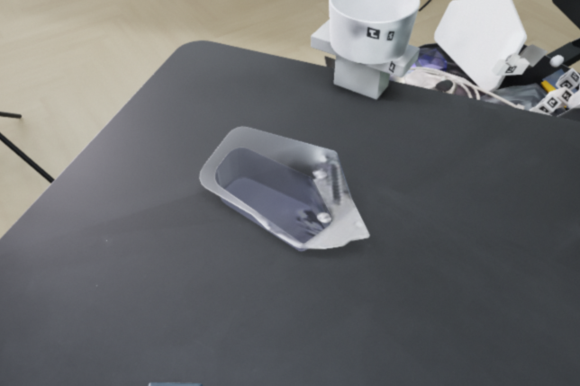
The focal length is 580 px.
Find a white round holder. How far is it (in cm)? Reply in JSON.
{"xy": [368, 38], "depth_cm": 76.7}
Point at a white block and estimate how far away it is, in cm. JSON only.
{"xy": [378, 83], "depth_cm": 84.6}
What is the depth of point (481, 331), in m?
0.595
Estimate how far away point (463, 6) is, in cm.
129.5
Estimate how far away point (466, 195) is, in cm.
73.0
